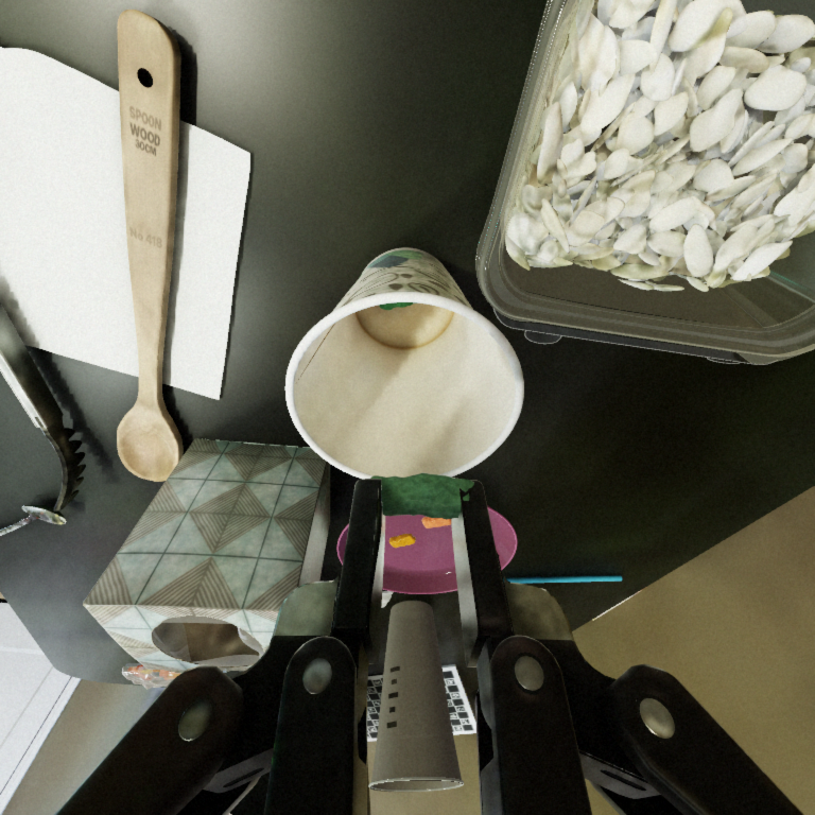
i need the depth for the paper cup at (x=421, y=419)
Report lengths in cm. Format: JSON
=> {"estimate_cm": 18.5}
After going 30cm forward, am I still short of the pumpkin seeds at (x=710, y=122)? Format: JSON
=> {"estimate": false}
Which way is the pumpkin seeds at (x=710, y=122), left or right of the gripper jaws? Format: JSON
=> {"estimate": "right"}
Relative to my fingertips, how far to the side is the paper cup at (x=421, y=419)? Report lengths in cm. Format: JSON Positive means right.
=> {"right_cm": 0.4}
